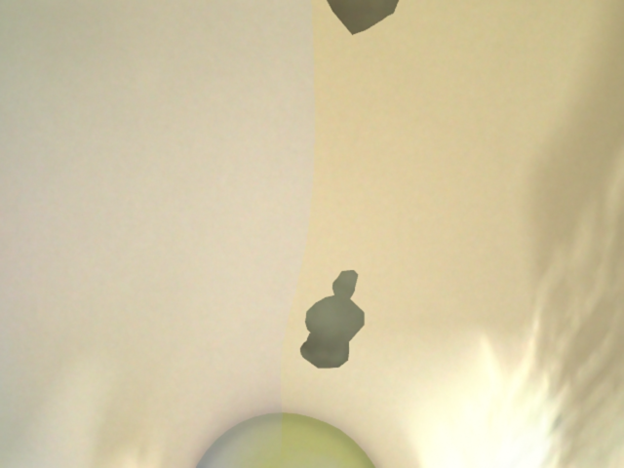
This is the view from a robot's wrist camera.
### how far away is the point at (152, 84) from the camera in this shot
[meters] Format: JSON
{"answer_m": 0.08}

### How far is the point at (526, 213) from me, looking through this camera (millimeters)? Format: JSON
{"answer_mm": 80}

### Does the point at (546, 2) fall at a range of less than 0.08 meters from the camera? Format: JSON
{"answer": true}

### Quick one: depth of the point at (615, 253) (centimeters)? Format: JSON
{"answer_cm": 6}

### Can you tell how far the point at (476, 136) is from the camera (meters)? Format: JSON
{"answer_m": 0.08}

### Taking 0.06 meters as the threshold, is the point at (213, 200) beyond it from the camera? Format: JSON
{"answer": true}

